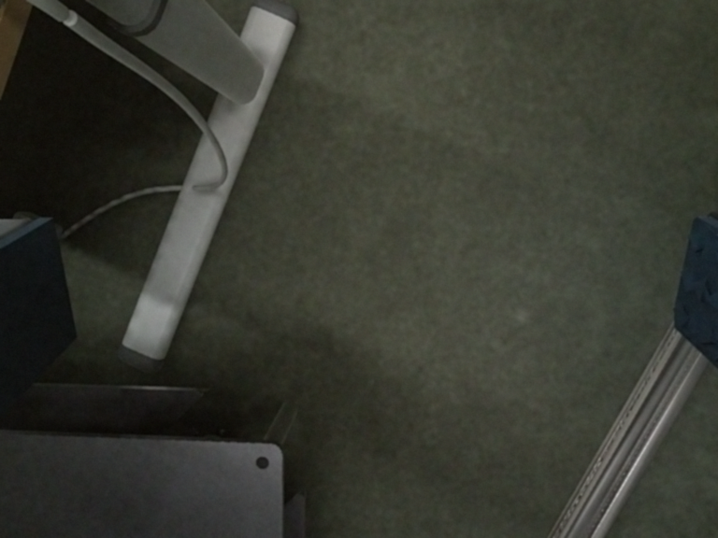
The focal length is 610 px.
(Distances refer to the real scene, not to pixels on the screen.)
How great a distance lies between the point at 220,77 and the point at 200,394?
370 millimetres

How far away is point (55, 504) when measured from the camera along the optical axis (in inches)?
23.43

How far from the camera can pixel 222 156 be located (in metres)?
0.625

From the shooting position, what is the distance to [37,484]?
1.948ft

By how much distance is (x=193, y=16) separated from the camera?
0.517m

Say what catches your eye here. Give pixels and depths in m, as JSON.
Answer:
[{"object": "power cord", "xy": [76, 22], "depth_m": 0.281}]

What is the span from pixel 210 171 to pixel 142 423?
33.1cm

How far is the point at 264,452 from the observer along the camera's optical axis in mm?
577

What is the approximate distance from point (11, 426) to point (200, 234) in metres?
0.331

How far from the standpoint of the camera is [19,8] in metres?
0.270

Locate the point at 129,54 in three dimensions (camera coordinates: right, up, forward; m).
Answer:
(-0.131, 0.122, 0.347)

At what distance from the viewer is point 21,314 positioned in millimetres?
82

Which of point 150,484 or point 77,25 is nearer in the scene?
point 77,25

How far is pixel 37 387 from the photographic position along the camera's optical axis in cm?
74.6

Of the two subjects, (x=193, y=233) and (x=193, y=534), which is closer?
(x=193, y=534)

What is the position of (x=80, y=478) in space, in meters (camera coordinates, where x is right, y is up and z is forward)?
(-0.270, -0.204, 0.591)

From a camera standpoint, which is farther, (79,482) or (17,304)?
(79,482)

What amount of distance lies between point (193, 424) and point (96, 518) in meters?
0.214
